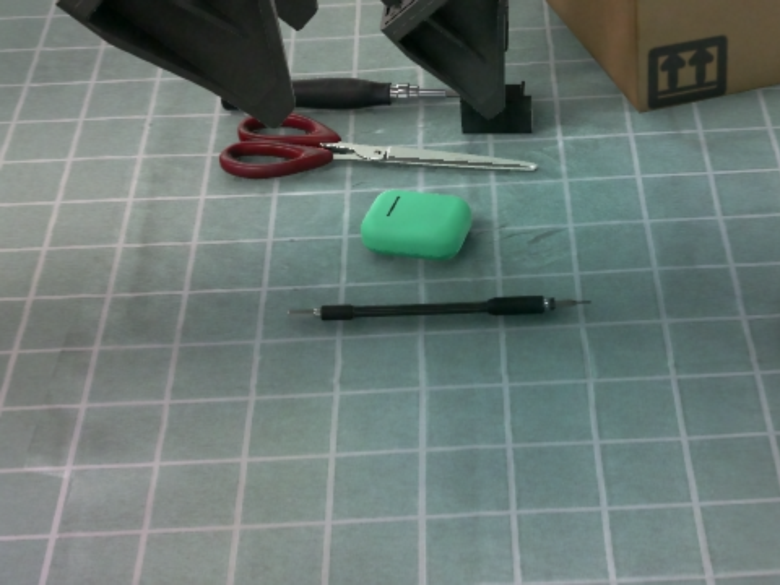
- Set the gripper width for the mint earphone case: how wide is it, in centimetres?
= 5.2
